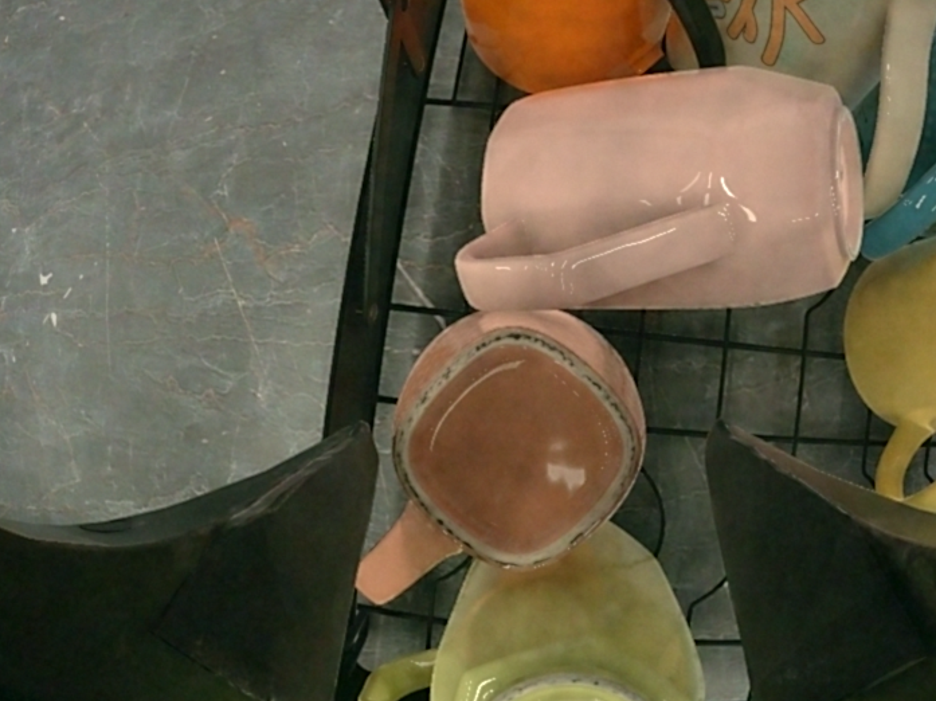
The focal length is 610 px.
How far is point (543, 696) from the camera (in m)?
0.122
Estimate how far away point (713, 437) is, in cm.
13.0
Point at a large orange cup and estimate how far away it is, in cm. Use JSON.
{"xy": [566, 8], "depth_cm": 18.2}
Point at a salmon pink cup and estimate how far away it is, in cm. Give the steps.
Position in the image: (489, 472)
Endpoints: (392, 439), (627, 494)
Size in pixels = √((627 - 392)² + (494 - 439)²) = 241 px
Real size ≈ 5.4 cm
Distance from the camera = focal length · real size / size in pixels = 610 · 5.4 / 241 = 13.7 cm
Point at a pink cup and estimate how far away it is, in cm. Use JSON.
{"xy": [713, 226], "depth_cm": 15.5}
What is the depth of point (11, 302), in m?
0.263
